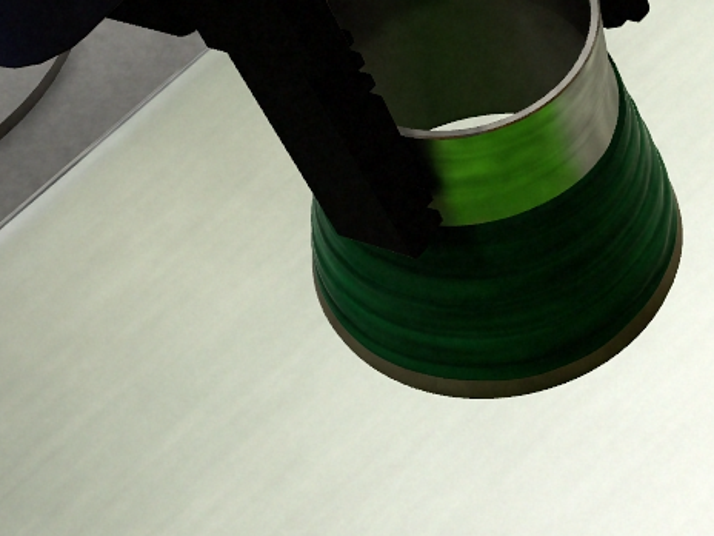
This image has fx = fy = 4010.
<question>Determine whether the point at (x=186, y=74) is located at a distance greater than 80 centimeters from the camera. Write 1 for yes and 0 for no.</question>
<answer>1</answer>
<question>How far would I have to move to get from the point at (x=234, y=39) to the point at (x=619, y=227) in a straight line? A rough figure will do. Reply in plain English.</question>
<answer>Straight line: 7 centimeters.</answer>
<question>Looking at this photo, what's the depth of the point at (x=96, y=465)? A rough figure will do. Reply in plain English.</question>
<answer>The point at (x=96, y=465) sits about 105 centimeters away.</answer>
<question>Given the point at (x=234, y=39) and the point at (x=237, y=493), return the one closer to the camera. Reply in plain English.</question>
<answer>That would be the point at (x=234, y=39).</answer>
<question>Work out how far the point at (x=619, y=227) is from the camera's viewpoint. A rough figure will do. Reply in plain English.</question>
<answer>Estimated at 59 centimeters.</answer>
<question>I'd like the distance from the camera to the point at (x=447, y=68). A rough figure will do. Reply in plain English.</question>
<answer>Roughly 62 centimeters from the viewpoint.</answer>
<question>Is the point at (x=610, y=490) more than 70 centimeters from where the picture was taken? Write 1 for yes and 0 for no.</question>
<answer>1</answer>
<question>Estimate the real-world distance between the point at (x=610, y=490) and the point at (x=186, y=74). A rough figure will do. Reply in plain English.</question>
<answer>approx 18 centimeters</answer>
